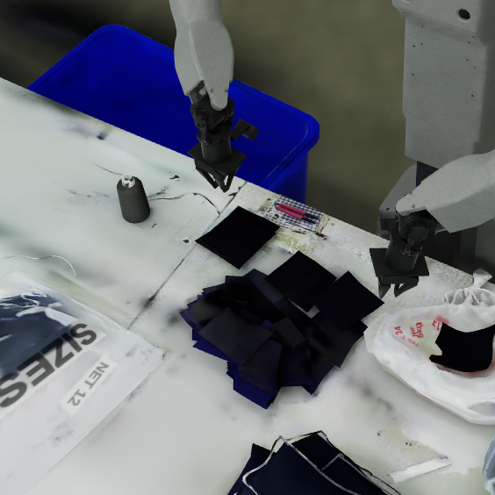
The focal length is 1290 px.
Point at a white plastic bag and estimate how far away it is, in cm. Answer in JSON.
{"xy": [485, 405], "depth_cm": 239.1}
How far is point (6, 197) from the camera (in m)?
2.85
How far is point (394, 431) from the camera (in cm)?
244.7
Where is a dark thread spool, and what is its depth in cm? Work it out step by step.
Location: (138, 210)
Edge pixels: (119, 201), (146, 195)
Span in the image = sqrt((146 - 119)^2 + (201 - 195)^2) = 28 px
True span ≈ 5.9 cm
Distance = focal length * true span / span in the image = 1290 * 5.9 / 28 = 271.8 cm
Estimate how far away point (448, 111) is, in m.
2.69
